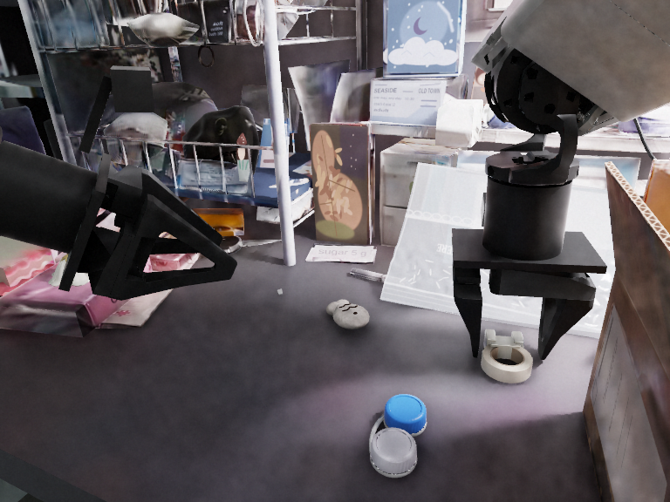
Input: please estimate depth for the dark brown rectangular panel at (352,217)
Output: 24.2 in
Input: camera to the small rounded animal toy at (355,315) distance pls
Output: 17.3 in
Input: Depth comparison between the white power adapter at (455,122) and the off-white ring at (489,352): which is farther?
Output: the white power adapter
